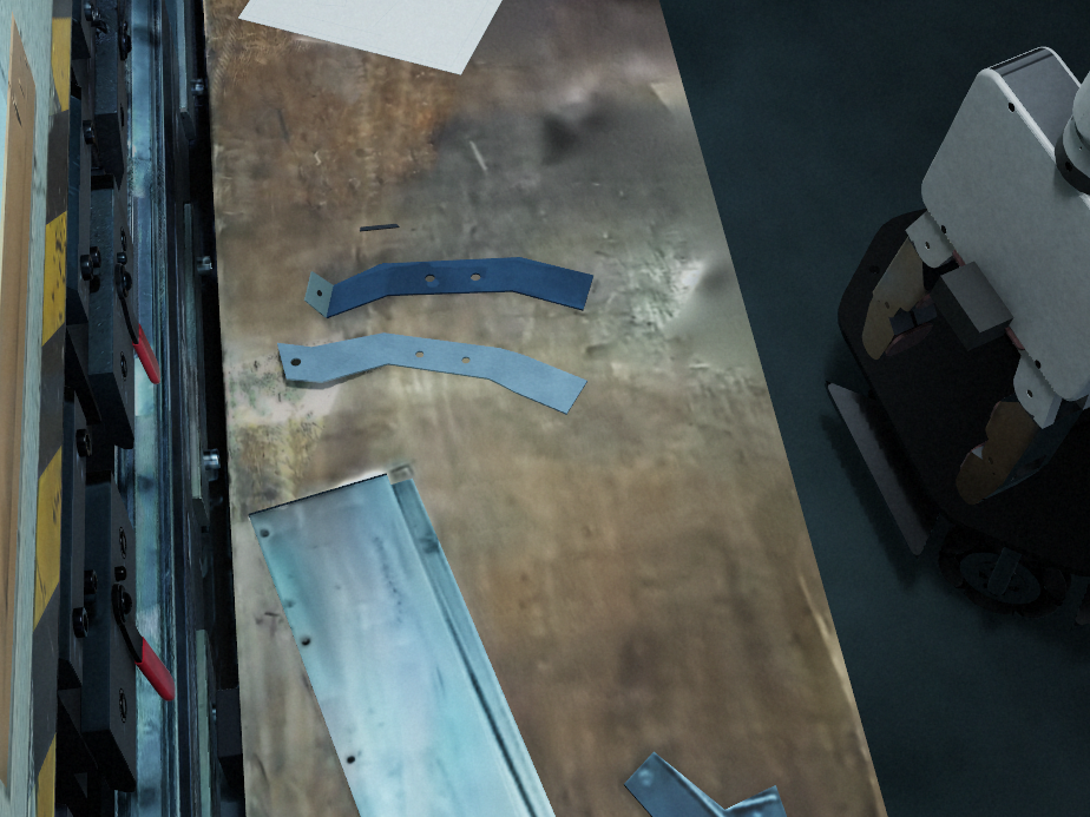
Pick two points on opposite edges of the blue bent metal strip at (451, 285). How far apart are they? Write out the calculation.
True size ≈ 22.4 cm
Endpoints: (306, 290), (592, 282)
Apparent size = sqrt((592 - 306)^2 + (290 - 282)^2) = 286 px
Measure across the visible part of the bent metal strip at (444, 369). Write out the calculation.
True size ≈ 23.3 cm
Endpoints: (278, 349), (583, 387)
Apparent size = sqrt((583 - 278)^2 + (387 - 349)^2) = 307 px
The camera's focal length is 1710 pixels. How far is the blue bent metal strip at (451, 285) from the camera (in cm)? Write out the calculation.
Distance from the camera = focal length * true size / apparent size = 1710 * 22.4 / 286 = 133.9 cm
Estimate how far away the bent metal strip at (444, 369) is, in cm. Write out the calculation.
Distance from the camera = focal length * true size / apparent size = 1710 * 23.3 / 307 = 129.8 cm
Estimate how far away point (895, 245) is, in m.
2.051
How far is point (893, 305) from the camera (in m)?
1.076
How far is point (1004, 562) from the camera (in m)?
1.856
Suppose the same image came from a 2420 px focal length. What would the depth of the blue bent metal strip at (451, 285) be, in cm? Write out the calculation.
Distance from the camera = focal length * true size / apparent size = 2420 * 22.4 / 286 = 189.5 cm
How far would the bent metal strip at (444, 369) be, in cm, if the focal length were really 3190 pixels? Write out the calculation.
Distance from the camera = focal length * true size / apparent size = 3190 * 23.3 / 307 = 242.1 cm
